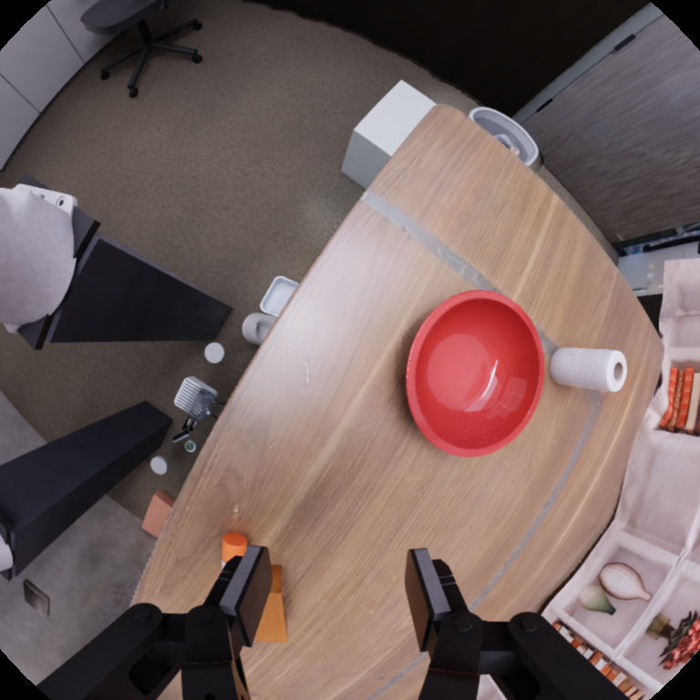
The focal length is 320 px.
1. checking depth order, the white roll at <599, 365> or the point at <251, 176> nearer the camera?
Pretty sure it's the white roll at <599, 365>.
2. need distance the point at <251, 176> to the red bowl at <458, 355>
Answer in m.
1.170 m
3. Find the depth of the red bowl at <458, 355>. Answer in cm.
The depth is 33.8 cm.
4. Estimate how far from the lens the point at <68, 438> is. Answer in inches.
Somewhere near 21.9 in.
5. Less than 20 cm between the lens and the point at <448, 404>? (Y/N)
N
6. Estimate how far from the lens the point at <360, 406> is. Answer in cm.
32.3 cm or so.
